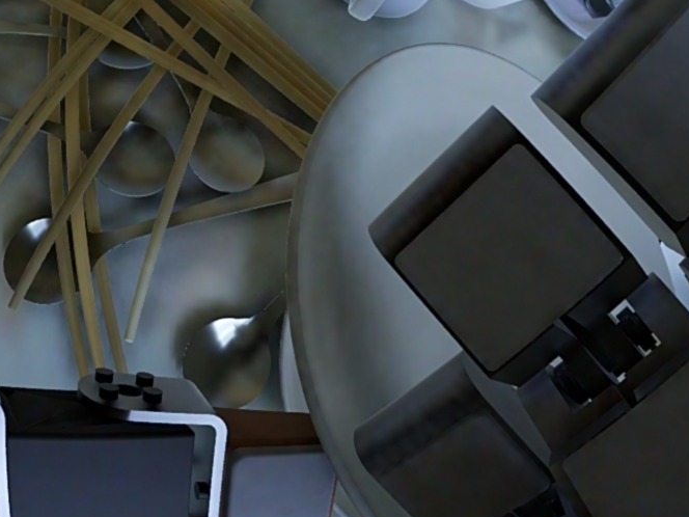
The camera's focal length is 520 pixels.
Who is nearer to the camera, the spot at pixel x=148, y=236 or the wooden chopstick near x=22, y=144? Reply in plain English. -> Going with the wooden chopstick near x=22, y=144.
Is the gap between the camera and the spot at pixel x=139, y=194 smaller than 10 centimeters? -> no
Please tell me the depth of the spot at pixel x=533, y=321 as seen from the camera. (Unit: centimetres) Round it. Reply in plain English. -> 7 centimeters.
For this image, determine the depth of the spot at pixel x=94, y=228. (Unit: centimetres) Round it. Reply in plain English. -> 21 centimeters from the camera.
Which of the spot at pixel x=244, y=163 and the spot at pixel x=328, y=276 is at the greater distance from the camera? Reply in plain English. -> The spot at pixel x=244, y=163 is further away.
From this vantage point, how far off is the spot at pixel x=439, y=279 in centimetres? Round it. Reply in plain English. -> Maybe 8 centimeters.
